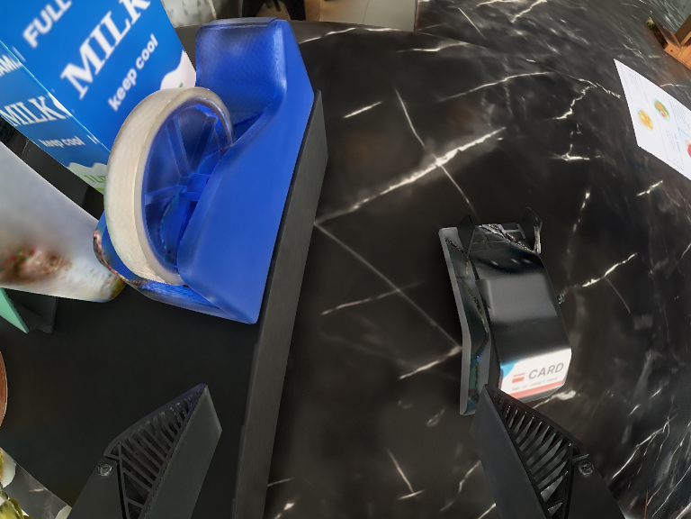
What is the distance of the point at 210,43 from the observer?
0.148m

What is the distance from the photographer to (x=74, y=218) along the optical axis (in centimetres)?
12.9

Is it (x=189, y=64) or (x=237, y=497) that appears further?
(x=189, y=64)

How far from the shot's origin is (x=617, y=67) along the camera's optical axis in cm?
37.1

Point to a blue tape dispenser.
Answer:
(247, 180)

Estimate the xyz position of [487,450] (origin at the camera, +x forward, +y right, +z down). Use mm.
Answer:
(100, 52, 70)

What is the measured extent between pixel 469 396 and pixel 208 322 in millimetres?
188

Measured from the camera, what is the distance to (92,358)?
0.562ft

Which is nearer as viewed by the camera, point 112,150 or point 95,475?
point 95,475

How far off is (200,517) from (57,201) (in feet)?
0.635

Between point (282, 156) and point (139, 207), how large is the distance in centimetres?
9.8

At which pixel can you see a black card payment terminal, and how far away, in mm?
(482, 280), 231 mm

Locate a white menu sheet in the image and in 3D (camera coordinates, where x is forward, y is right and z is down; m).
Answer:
(671, 135), at (0.337, 0.545, -0.207)

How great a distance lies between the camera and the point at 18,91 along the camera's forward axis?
8.0 cm

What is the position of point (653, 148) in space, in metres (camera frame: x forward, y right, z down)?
(0.327, 0.462, -0.167)

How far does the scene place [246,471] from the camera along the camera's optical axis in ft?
0.546

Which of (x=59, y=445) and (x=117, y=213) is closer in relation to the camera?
(x=117, y=213)

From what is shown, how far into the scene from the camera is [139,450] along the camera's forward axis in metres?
0.081

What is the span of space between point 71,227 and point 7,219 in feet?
0.142

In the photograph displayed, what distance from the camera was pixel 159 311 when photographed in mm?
180
